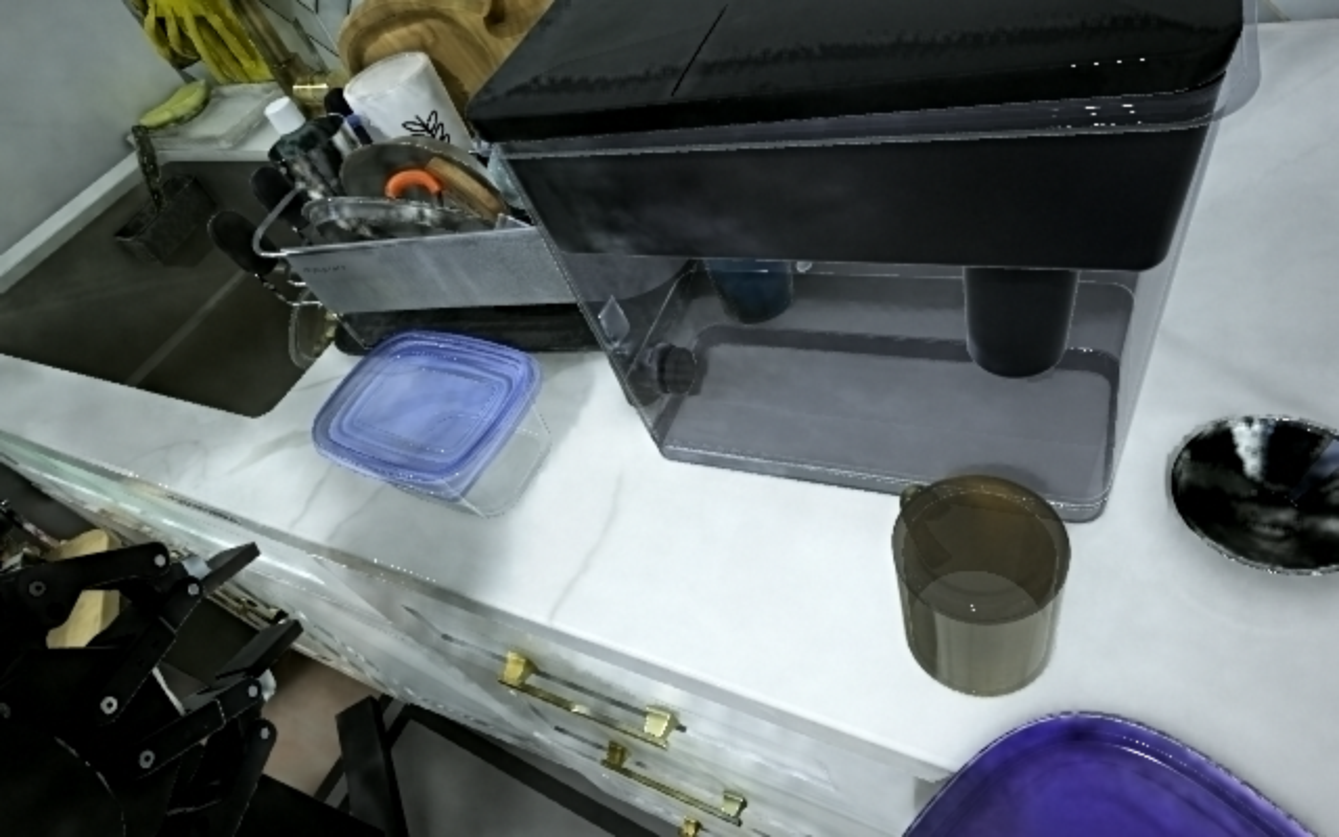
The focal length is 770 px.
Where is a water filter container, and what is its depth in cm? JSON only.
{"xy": [1038, 220], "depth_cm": 27.2}
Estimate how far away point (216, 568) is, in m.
0.34
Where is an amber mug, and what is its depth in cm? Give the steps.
Location: (978, 549)
Endpoints: (898, 585), (1064, 585)
Size in pixels = 1064 - 898 = 166 px
Actual size ≈ 6.5 cm
Depth = focal length × actual size / size in pixels = 770 × 6.5 / 166 = 30.2 cm
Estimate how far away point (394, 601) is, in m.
0.66
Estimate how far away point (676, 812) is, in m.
1.03
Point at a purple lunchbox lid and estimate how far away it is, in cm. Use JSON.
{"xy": [417, 398], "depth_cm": 52.5}
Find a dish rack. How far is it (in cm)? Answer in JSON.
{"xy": [413, 285], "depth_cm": 57.4}
